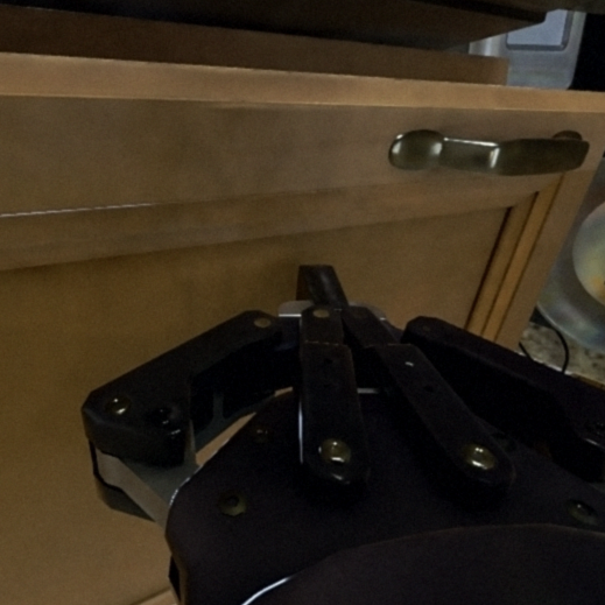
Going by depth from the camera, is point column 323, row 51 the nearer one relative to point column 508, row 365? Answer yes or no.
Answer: no
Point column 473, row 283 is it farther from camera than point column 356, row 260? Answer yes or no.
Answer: yes
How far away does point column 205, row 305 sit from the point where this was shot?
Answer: Around 6.7 inches.
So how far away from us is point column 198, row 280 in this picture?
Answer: Its depth is about 6.4 inches.
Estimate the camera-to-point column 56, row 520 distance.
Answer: That's 6.9 inches.
